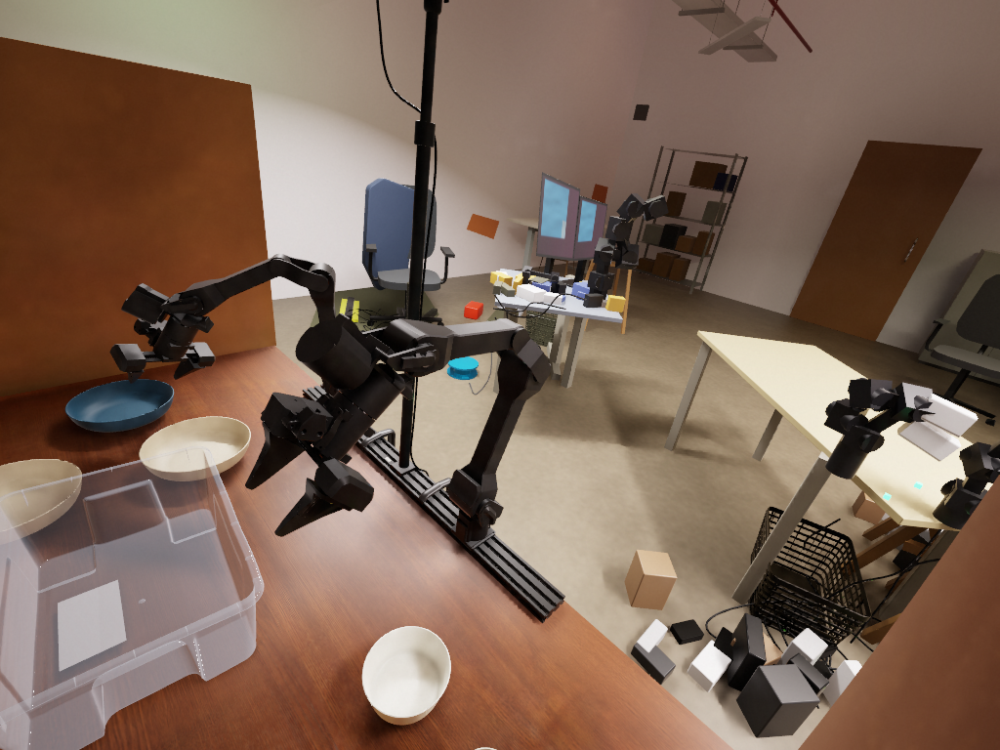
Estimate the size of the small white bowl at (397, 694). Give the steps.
Physical span ≈ 12.1 cm
Edge pixels: (375, 642), (436, 704)
Span in the image = √((436 - 375)² + (704 - 642)²) = 87 px
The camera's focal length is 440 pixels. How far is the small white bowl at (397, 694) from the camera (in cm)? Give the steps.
Distance = focal length · physical span / span in the image = 440 · 12.1 / 87 = 61.2 cm
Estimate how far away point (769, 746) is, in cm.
128.0
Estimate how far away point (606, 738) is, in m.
0.601
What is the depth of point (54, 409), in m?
1.064
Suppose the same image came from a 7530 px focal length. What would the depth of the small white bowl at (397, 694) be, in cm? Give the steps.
Distance = focal length · physical span / span in the image = 7530 · 12.1 / 87 = 1047.3 cm
